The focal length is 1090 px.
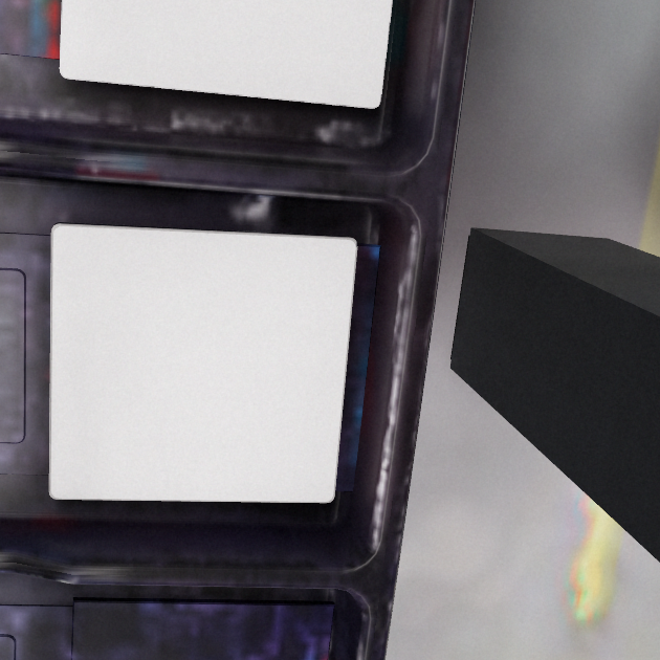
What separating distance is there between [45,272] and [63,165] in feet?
0.07

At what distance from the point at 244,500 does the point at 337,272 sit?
0.04 m

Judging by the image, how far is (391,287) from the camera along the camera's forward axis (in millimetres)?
174

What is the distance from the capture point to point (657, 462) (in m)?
0.64

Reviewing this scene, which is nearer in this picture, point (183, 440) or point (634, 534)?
point (183, 440)

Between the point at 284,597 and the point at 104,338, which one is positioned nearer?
the point at 104,338

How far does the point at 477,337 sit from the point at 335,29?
2.615 feet

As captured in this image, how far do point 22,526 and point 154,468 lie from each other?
2.4 centimetres

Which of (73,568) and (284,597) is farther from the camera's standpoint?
(284,597)

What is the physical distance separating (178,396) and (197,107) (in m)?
0.04

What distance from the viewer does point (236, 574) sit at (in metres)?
0.17

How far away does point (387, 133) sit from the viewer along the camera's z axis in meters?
0.17

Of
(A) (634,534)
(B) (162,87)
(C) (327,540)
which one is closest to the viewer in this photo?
(B) (162,87)

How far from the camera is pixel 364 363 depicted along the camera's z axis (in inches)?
7.18

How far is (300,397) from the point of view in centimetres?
17.9

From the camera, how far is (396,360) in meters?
0.17

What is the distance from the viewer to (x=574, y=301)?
0.77 metres

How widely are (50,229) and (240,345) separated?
0.04 m

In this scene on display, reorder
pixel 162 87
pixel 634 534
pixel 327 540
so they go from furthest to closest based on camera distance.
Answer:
pixel 634 534 → pixel 327 540 → pixel 162 87

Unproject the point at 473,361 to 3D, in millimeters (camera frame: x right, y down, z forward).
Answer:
(124, 28, 958)

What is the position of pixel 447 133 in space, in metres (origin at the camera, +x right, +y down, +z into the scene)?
(0.017, -0.029, 0.165)

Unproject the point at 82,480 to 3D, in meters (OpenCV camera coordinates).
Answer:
(-0.040, 0.025, 0.175)

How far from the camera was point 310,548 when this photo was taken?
183 mm
